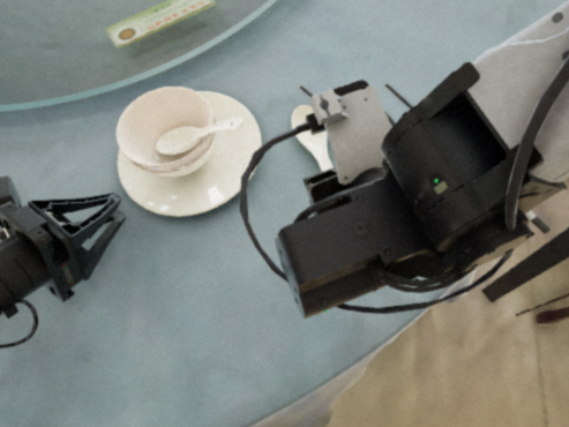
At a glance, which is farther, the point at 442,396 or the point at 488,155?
the point at 442,396

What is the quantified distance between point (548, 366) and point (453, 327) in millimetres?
255

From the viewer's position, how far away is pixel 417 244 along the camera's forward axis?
23.8 centimetres

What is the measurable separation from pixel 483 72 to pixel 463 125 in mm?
27

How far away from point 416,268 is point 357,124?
134 mm

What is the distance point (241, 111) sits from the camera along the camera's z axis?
0.551m

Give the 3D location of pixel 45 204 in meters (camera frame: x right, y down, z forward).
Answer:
(-0.243, -0.009, 0.444)

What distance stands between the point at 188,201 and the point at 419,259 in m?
0.324

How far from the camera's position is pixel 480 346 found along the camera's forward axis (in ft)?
3.637

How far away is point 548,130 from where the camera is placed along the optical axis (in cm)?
16.3

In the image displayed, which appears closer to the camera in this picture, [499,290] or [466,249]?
[466,249]

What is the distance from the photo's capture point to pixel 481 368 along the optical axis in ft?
3.568

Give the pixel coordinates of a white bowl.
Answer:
(179,172)

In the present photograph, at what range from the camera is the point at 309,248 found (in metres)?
0.240

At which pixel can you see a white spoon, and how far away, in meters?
(182,139), 0.518 meters

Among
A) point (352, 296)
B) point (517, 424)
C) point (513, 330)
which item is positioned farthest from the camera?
point (513, 330)

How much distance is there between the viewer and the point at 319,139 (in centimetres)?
53.5

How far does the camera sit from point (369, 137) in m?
0.339

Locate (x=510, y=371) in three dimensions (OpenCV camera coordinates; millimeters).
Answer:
(596, 414, 1077)
